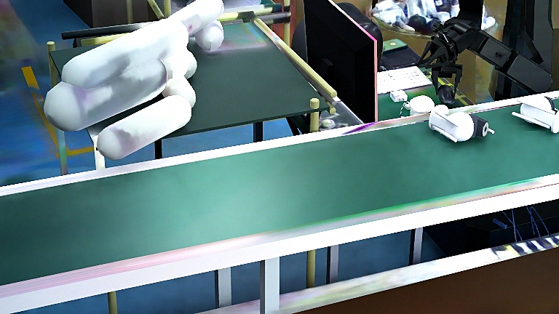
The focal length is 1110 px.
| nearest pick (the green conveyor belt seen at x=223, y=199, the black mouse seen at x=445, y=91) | The green conveyor belt. |
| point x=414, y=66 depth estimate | 4.01 m. |
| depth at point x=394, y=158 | 3.25 m. |
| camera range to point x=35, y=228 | 2.90 m. |
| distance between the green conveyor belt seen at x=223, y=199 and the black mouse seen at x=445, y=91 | 1.06 m. |
